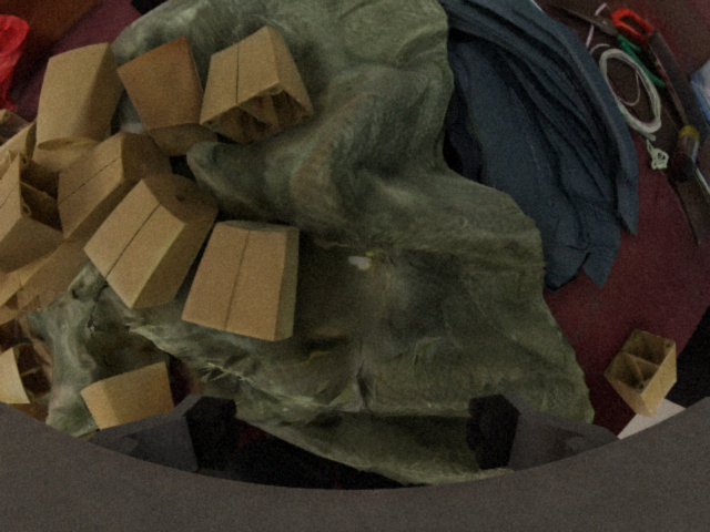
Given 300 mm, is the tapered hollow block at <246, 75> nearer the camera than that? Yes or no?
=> Yes
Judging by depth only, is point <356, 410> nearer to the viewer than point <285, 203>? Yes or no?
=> Yes
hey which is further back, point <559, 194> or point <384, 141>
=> point <559, 194>
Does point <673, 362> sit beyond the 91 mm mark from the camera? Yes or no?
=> Yes
